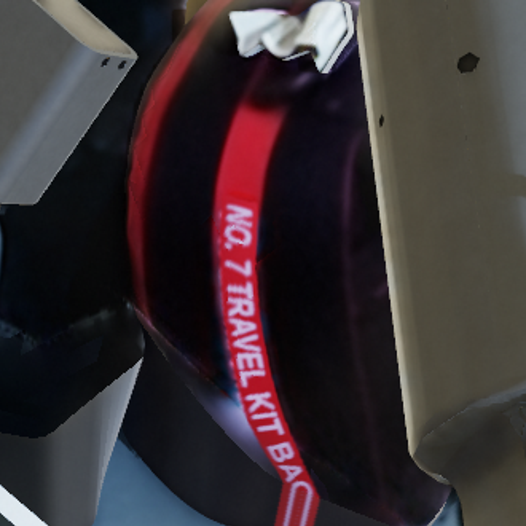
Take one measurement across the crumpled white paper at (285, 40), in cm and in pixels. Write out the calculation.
Physical size ≈ 9.6 cm
Edges: (237, 47), (353, 32)
Size in the image = √((353 - 237)² + (47 - 32)²) = 117 px
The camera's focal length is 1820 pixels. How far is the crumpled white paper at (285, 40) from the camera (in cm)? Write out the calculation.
Depth = focal length · physical size / size in the image = 1820 · 9.6 / 117 = 149.3 cm
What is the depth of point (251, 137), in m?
1.464
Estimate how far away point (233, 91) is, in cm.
149.4
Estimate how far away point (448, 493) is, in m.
1.772
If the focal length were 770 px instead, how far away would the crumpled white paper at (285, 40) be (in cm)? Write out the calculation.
Depth = focal length · physical size / size in the image = 770 · 9.6 / 117 = 63.2 cm
